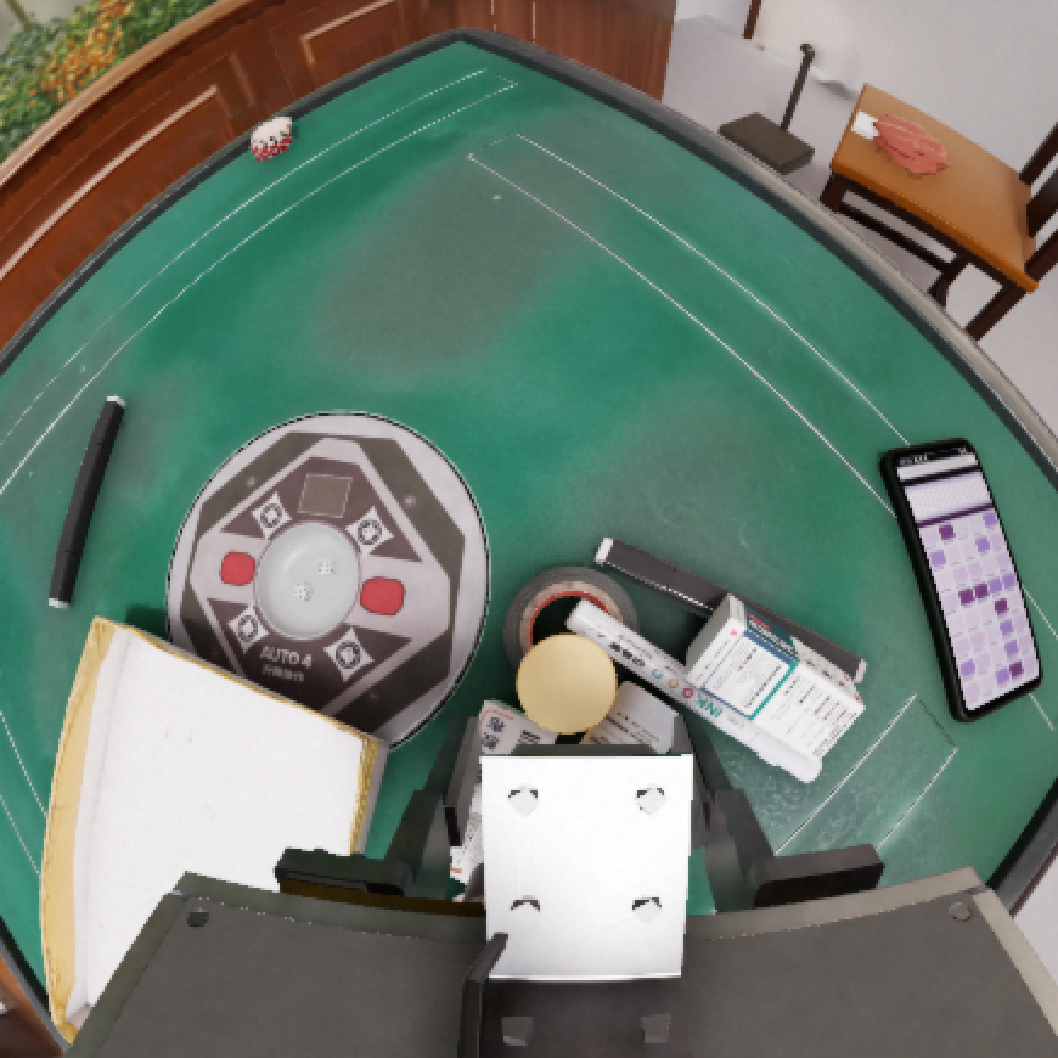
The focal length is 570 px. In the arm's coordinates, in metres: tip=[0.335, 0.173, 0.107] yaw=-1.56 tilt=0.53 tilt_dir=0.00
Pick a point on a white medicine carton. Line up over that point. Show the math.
White medicine carton: at (726, 650)
Where the gripper would land: (573, 726)
Error right in the image ≈ 0.063 m
Error up in the image ≈ 0.030 m
Image right, in the arm's axes = (cos(yaw), sin(yaw)) = (cos(-1.56), sin(-1.56)) = (0.011, -1.000)
Image up, in the arm's axes = (-sin(yaw), cos(yaw)) = (1.000, 0.011)
Move = error right × image right + error up × image up = 0.063 × (0.011, -1.000) + 0.030 × (1.000, 0.011) = (0.031, -0.063) m
Target = tip + move = (0.335, 0.173) + (0.031, -0.063) = (0.366, 0.110) m
Length of the move = √(0.031² + (-0.063)²) = 0.070 m
Lined up to begin with (within 0.02 m)? 0.070 ≥ 0.02, so no
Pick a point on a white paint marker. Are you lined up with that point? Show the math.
White paint marker: at (645, 660)
Where the gripper would land: (573, 726)
Error right in the image ≈ 0.031 m
Error up in the image ≈ 0.028 m
Image right, in the arm's axes = (cos(yaw), sin(yaw)) = (cos(-1.56), sin(-1.56)) = (0.011, -1.000)
Image up, in the arm's axes = (-sin(yaw), cos(yaw)) = (1.000, 0.011)
Move = error right × image right + error up × image up = 0.031 × (0.011, -1.000) + 0.028 × (1.000, 0.011) = (0.028, -0.031) m
Target = tip + move = (0.335, 0.173) + (0.028, -0.031) = (0.363, 0.142) m
Length of the move = √(0.028² + (-0.031)²) = 0.042 m
Lined up (within 0.02 m)? 0.042 ≥ 0.02, so no
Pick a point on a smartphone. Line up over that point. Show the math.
Smartphone: at (971, 563)
Where the gripper would land: (573, 726)
Error right in the image ≈ 0.232 m
Error up in the image ≈ 0.077 m
Image right, in the arm's axes = (cos(yaw), sin(yaw)) = (cos(-1.56), sin(-1.56)) = (0.011, -1.000)
Image up, in the arm's axes = (-sin(yaw), cos(yaw)) = (1.000, 0.011)
Move = error right × image right + error up × image up = 0.232 × (0.011, -1.000) + 0.077 × (1.000, 0.011) = (0.080, -0.231) m
Target = tip + move = (0.335, 0.173) + (0.080, -0.231) = (0.415, -0.058) m
Length of the move = √(0.080² + (-0.231)²) = 0.244 m
Lined up to begin with (within 0.02 m)? 0.244 ≥ 0.02, so no
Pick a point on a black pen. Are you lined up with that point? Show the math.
Black pen: at (93, 458)
Where the gripper would land: (573, 726)
Error right in the image ≈ -0.317 m
Error up in the image ≈ 0.148 m
Image right, in the arm's axes = (cos(yaw), sin(yaw)) = (cos(-1.56), sin(-1.56)) = (0.011, -1.000)
Image up, in the arm's axes = (-sin(yaw), cos(yaw)) = (1.000, 0.011)
Move = error right × image right + error up × image up = -0.317 × (0.011, -1.000) + 0.148 × (1.000, 0.011) = (0.145, 0.319) m
Target = tip + move = (0.335, 0.173) + (0.145, 0.319) = (0.480, 0.492) m
Length of the move = √(0.145² + 0.319²) = 0.350 m
Lined up (within 0.02 m)? 0.350 ≥ 0.02, so no
